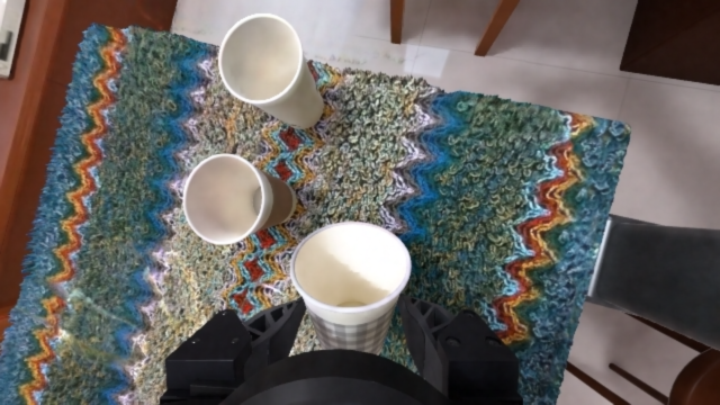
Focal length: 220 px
is the grey checked paper cup seen at (365,294) closer than 10 inches to the camera
Reply YES or NO.
YES.
What's the camera depth reading for the white paper cup seen at (270,46)? Roughly is fine.
The camera is 8 inches from the white paper cup seen at (270,46).
Figure out the depth difference between pixel (465,126) and the closer pixel (225,386)
Roughly is fine.
Estimated 6 inches.
which is nearer, pixel (500,348) or pixel (330,51)
Closer: pixel (500,348)
Checking: how far is pixel (75,216) from my camera right now? Roughly is fine.
I'd estimate 12 inches.
Could you estimate how far pixel (59,350) is from the camera? Roughly is fine.
The camera is 12 inches from pixel (59,350).
